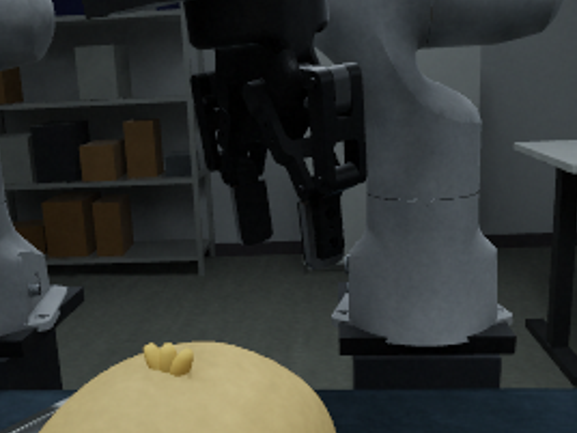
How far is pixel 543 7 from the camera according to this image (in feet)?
2.273

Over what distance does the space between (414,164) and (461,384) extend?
21.9 centimetres

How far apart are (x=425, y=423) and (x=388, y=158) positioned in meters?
0.256

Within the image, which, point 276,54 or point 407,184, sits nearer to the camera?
point 276,54

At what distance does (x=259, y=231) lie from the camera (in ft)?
1.527

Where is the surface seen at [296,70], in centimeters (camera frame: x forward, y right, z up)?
(37.5, 0.3, 7.1)

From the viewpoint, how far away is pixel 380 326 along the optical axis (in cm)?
74.4

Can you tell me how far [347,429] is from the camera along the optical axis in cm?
58.1

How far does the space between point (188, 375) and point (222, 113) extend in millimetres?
255

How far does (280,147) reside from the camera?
385mm

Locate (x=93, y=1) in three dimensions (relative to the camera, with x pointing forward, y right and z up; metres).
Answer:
(0.385, -0.099, 0.108)

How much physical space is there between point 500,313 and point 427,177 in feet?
0.597

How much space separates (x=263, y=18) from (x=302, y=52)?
0.085 feet

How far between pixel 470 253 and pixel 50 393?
42.0 cm

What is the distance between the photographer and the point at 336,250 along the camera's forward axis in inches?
15.76

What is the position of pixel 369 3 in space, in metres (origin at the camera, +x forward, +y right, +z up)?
(0.683, 0.070, 0.186)

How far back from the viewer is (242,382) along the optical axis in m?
0.196

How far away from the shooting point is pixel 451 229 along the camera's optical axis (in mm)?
722

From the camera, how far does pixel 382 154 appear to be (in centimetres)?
72.6
